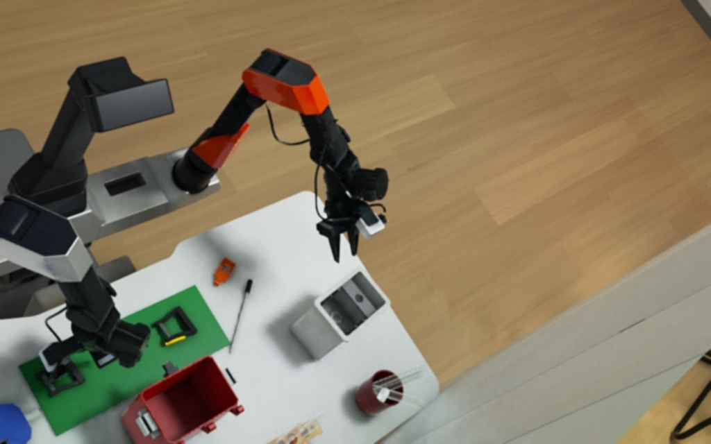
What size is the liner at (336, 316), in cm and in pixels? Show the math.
Actual size ≈ 21.0 cm
Edges: (302, 345), (376, 284)
Size in pixels = √((376 - 302)² + (345 - 284)²) = 96 px
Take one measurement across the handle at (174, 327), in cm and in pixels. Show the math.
Actual size ≈ 5.7 cm
Edges: (166, 315), (182, 337)
Size in pixels = √((182 - 166)² + (337 - 315)²) = 27 px
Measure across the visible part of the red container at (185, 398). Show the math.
Actual size ≈ 22.0 cm
Edges: (128, 432), (231, 371)
Size in pixels = √((231 - 128)² + (432 - 371)²) = 120 px
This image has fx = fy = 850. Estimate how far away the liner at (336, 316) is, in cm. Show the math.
Depth = focal length × actual size / size in pixels = 850 × 21.0 / 96 = 185.9 cm
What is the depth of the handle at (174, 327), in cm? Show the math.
Depth = focal length × actual size / size in pixels = 850 × 5.7 / 27 = 179.4 cm
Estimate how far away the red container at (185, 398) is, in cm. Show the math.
Depth = focal length × actual size / size in pixels = 850 × 22.0 / 120 = 155.8 cm
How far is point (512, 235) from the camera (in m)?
3.491
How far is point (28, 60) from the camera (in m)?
2.789
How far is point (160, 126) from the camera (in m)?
2.915
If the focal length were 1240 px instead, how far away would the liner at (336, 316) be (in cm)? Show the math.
Depth = focal length × actual size / size in pixels = 1240 × 21.0 / 96 = 271.2 cm
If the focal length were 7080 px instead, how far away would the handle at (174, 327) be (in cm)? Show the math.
Depth = focal length × actual size / size in pixels = 7080 × 5.7 / 27 = 1494.7 cm
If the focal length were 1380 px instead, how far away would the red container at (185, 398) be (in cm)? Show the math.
Depth = focal length × actual size / size in pixels = 1380 × 22.0 / 120 = 253.0 cm
